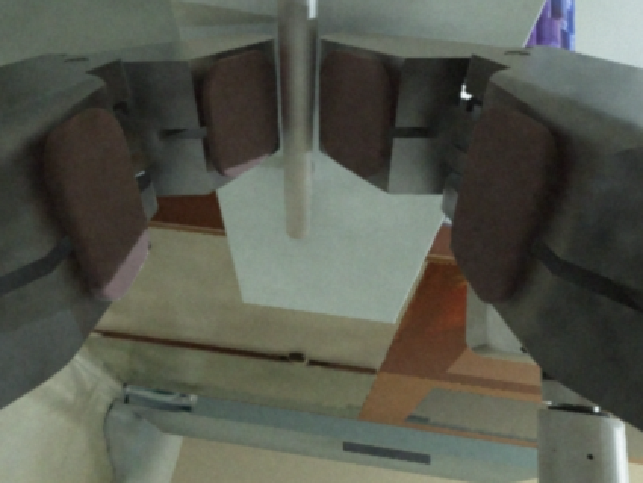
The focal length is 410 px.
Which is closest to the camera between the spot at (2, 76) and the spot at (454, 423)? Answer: the spot at (2, 76)
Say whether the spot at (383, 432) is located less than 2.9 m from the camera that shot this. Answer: yep
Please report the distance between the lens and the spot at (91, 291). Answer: 0.06 m
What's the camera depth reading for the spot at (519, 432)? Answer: 1.27 m
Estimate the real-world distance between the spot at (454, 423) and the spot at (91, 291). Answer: 1.43 m
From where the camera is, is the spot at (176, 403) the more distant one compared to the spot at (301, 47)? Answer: yep
